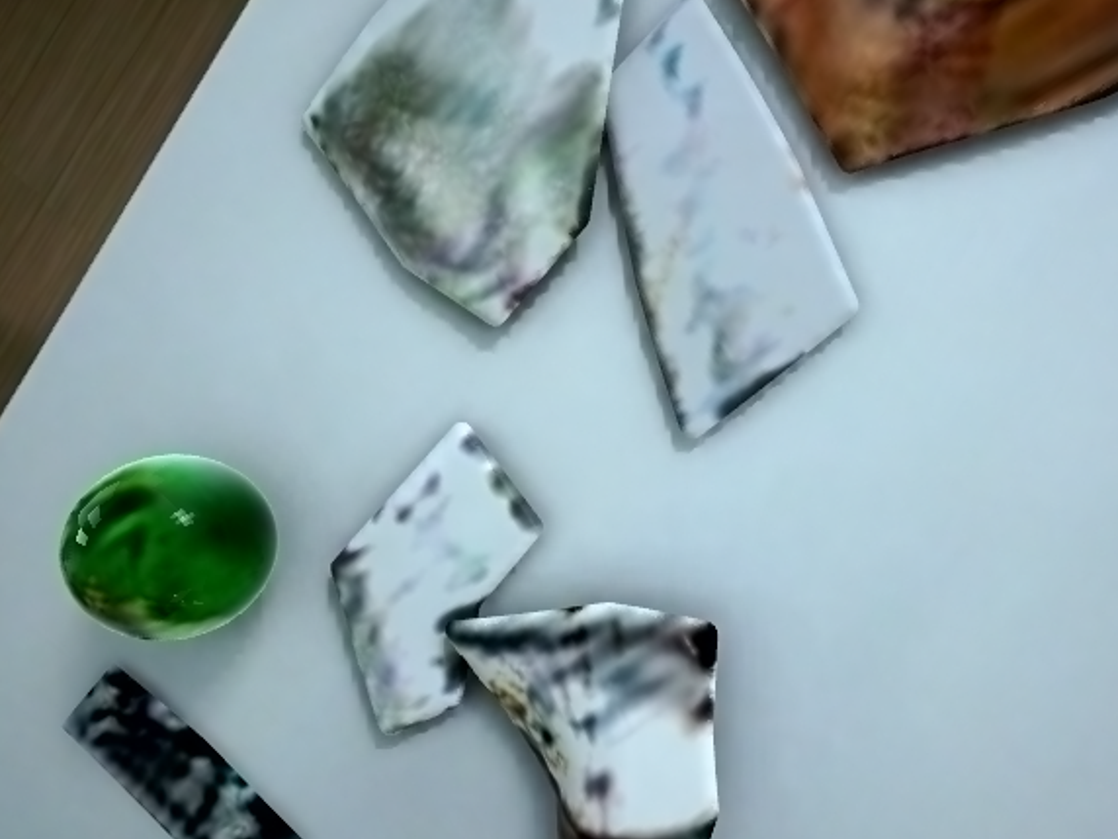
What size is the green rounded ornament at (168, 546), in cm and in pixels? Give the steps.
Real span ≈ 6.1 cm
Edge pixels: (168, 455), (168, 639)
Span in pixels = 639 - 455 = 184 px
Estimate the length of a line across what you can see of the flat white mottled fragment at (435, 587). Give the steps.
Real span ≈ 8.9 cm
Edge pixels: (361, 670), (521, 493)
Span in pixels = √((521 - 361)² + (670 - 493)²) = 239 px
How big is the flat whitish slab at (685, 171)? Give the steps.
Real span ≈ 12.4 cm
Edge pixels: (633, 51), (774, 377)
Span in pixels = √((774 - 633)² + (377 - 51)²) = 355 px
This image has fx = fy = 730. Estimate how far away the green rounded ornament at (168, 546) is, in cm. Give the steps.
Distance from the camera = focal length · real span / span in pixels = 730 · 6.1 / 184 = 24.2 cm
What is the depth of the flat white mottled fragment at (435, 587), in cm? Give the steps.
Distance from the camera = focal length · real span / span in pixels = 730 · 8.9 / 239 = 27.2 cm
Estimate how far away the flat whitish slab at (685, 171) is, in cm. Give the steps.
Distance from the camera = focal length · real span / span in pixels = 730 · 12.4 / 355 = 25.5 cm
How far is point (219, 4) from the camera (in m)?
1.09
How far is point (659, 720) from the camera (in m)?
0.23
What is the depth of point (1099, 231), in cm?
23.8
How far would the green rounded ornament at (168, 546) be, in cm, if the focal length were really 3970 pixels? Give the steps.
Distance from the camera = focal length · real span / span in pixels = 3970 · 6.1 / 184 = 131.6 cm
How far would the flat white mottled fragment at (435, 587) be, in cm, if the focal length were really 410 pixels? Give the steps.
Distance from the camera = focal length · real span / span in pixels = 410 · 8.9 / 239 = 15.3 cm
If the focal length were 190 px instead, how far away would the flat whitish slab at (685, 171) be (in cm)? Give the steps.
Distance from the camera = focal length · real span / span in pixels = 190 · 12.4 / 355 = 6.6 cm
